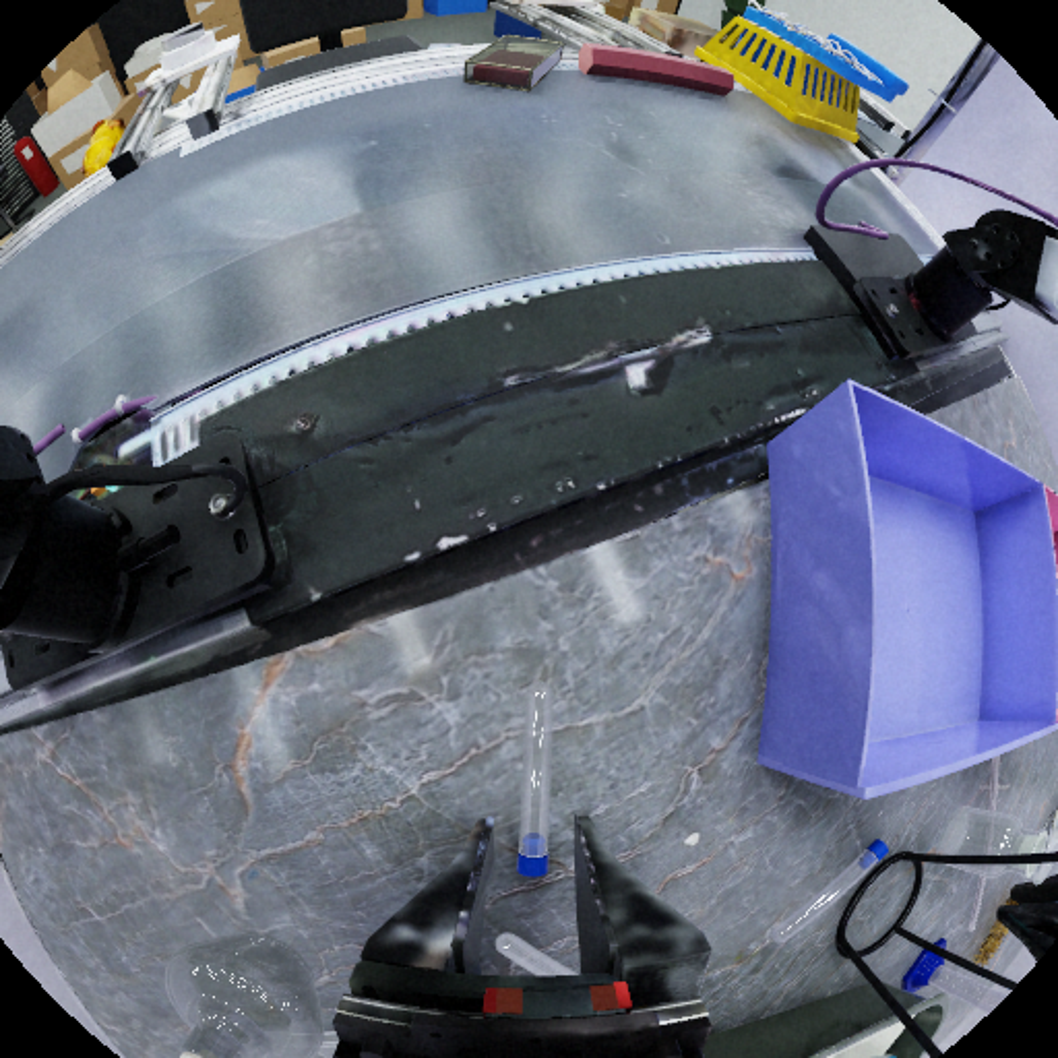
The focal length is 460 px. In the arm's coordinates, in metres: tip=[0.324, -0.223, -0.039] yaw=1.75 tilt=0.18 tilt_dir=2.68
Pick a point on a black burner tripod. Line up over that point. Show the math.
Black burner tripod: pixel (839, 941)
Where the gripper would land: (530, 837)
Error right in the image ≈ 0.191 m
Error up in the image ≈ -0.125 m
Image right, in the arm's axes = (cos(yaw), sin(yaw)) = (cos(1.75), sin(1.75)) = (-0.178, 0.984)
Image up, in the arm's axes = (-sin(yaw), cos(yaw)) = (-0.984, -0.178)
Move = error right * image right + error up * image up = 0.191 * (-0.178, 0.984) + (-0.125) * (-0.984, -0.178) = (0.089, 0.210) m
New position = tip + move = (0.324, -0.223) + (0.089, 0.210) = (0.413, -0.013) m
Length of the move = sqrt(0.089^2 + 0.210^2) = 0.228 m
Already lined up (within 0.02 m)? 0.228 >= 0.02, so no
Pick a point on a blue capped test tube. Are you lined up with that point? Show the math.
Blue capped test tube: pixel (534, 769)
Where the gripper would land: (530, 837)
Error right in the image ≈ 0.003 m
Error up in the image ≈ 0.031 m
Image right, in the arm's axes = (cos(yaw), sin(yaw)) = (cos(1.75), sin(1.75)) = (-0.178, 0.984)
Image up, in the arm's axes = (-sin(yaw), cos(yaw)) = (-0.984, -0.178)
Move = error right * image right + error up * image up = 0.003 * (-0.178, 0.984) + 0.031 * (-0.984, -0.178) = (-0.031, -0.003) m
New position = tip + move = (0.324, -0.223) + (-0.031, -0.003) = (0.293, -0.226) m
Length of the move = sqrt((-0.031)^2 + (-0.003)^2) = 0.031 m
Lined up (within 0.02 m)? 0.031 >= 0.02, so no
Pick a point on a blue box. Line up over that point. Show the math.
Blue box: pixel (953, 581)
Where the gripper would land: (530, 837)
Error right in the image ≈ 0.297 m
Error up in the image ≈ 0.101 m
Image right, in the arm's axes = (cos(yaw), sin(yaw)) = (cos(1.75), sin(1.75)) = (-0.178, 0.984)
Image up, in the arm's axes = (-sin(yaw), cos(yaw)) = (-0.984, -0.178)
Move = error right * image right + error up * image up = 0.297 * (-0.178, 0.984) + 0.101 * (-0.984, -0.178) = (-0.152, 0.274) m
New position = tip + move = (0.324, -0.223) + (-0.152, 0.274) = (0.172, 0.051) m
Length of the move = sqrt((-0.152)^2 + 0.274^2) = 0.313 m
Already lined up (within 0.02 m)? 0.313 >= 0.02, so no
